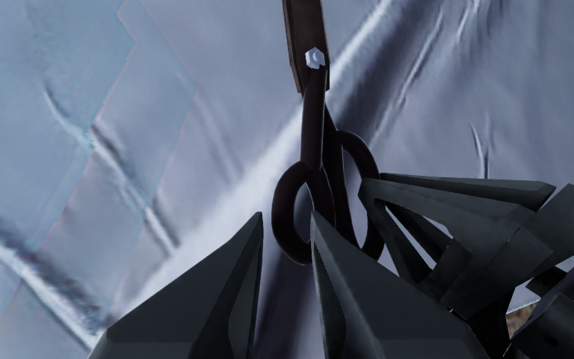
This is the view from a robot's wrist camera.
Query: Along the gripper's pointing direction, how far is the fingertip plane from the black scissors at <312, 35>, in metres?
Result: 0.070 metres
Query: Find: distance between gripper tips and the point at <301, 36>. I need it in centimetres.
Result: 10.6 centimetres
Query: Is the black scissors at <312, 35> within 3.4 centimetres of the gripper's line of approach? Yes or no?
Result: no
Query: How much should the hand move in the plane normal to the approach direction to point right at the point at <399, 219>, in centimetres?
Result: 7.4 centimetres right / 2.2 centimetres down
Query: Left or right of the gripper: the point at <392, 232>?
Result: right
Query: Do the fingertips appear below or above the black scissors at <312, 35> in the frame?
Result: below
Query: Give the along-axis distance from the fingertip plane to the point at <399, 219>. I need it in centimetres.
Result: 2.6 centimetres
